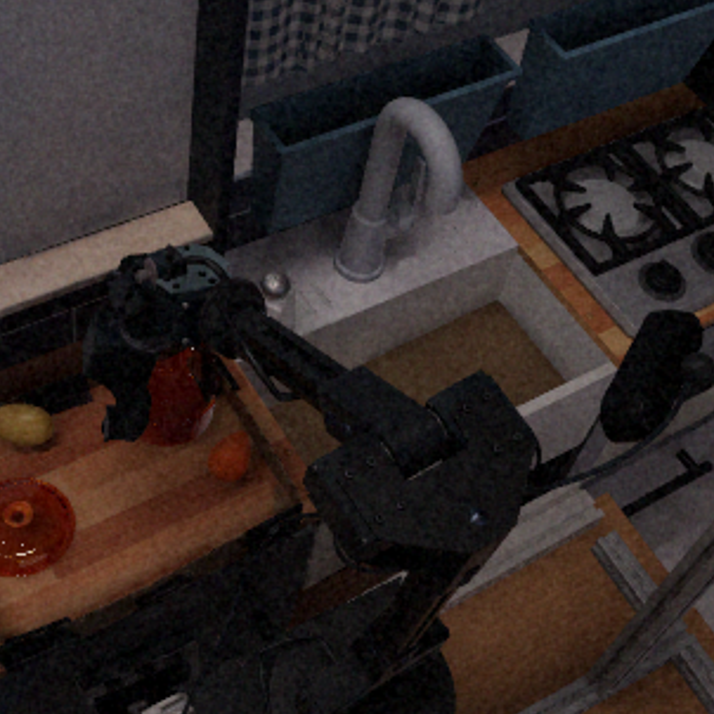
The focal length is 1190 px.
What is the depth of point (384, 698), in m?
0.764
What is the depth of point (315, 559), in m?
1.044
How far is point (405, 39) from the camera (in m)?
1.000
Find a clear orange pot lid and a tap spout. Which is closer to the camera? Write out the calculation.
Clear orange pot lid: at (20, 523), depth ≈ 90.6 cm
Tap spout: at (374, 187), depth ≈ 103.6 cm
Comparison: 90.6 < 103.6
Answer: clear orange pot lid
